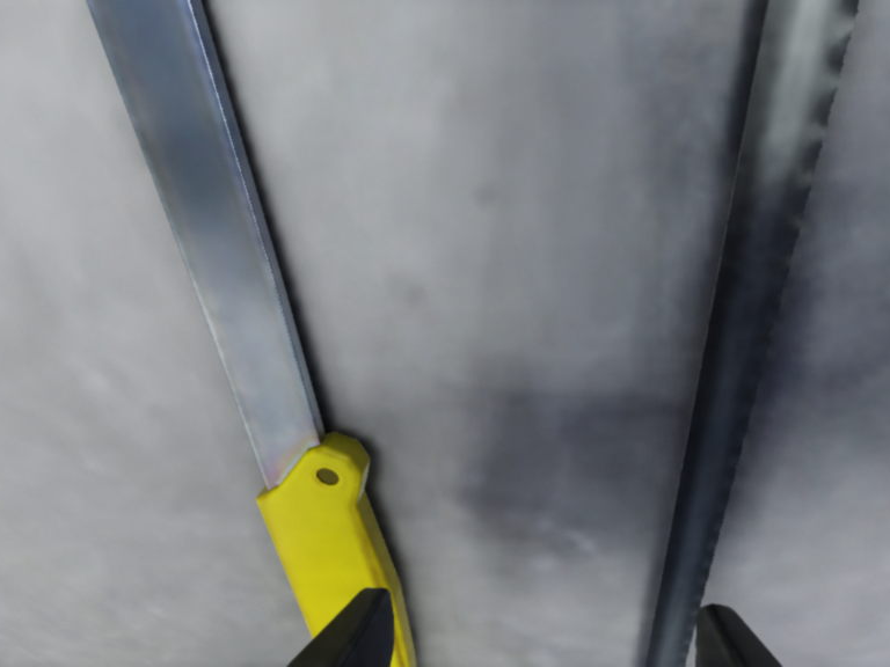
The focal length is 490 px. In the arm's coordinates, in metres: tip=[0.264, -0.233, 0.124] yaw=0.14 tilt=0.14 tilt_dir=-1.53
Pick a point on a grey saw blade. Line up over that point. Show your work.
Grey saw blade: at (737, 334)
Going straight down, the gripper lands at: (544, 480)
Gap right in the image: about 0.032 m
Gap up in the image: about 0.047 m
Image right, in the arm's axes = (cos(yaw), sin(yaw)) = (cos(0.14), sin(0.14)) = (0.990, 0.140)
Image up, in the arm's axes = (-sin(yaw), cos(yaw)) = (-0.140, 0.990)
Move = gap right * image right + gap up * image up = 0.032 * (0.990, 0.140) + 0.047 * (-0.140, 0.990) = (0.025, 0.051) m
Goal = tip + move = (0.264, -0.233) + (0.025, 0.051) = (0.289, -0.182) m
Distance to move = sqrt(0.025^2 + 0.051^2) = 0.057 m
Lined up already (within 0.02 m)? 0.057 >= 0.02, so no
